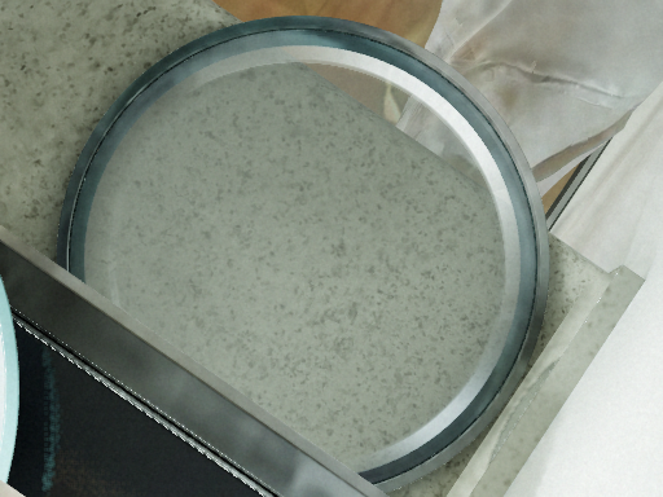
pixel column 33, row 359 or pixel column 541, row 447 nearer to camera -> pixel column 33, row 359
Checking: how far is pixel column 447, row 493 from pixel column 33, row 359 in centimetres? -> 37.4
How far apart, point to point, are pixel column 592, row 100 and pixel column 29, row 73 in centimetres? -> 72.0
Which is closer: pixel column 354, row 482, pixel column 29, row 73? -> pixel column 354, row 482
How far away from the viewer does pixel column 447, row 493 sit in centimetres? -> 114.8
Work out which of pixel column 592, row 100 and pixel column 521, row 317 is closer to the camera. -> pixel column 521, row 317
